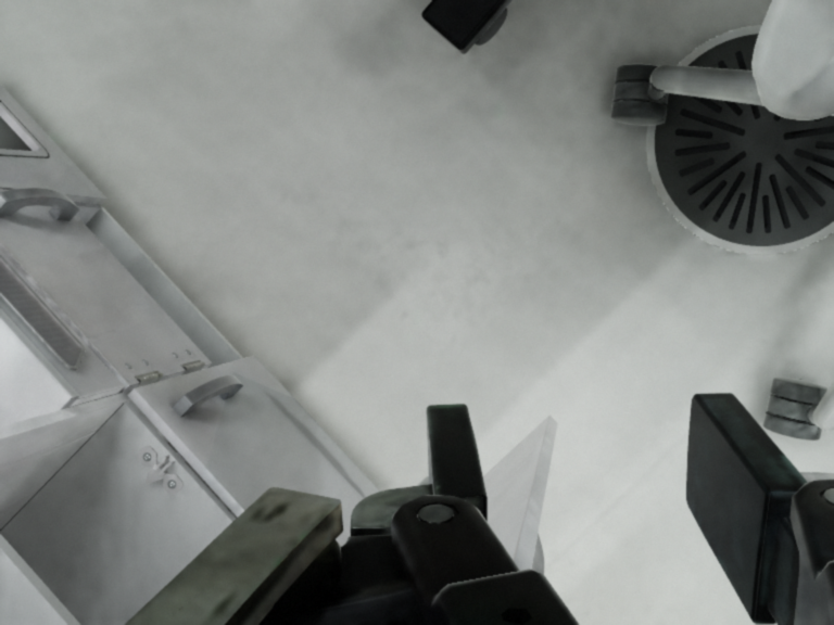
**Question:** I want to know the distance between the gripper fingertips and the spot at <522, 525>.
(A) 0.265m
(B) 0.155m
**Answer:** (A) 0.265m

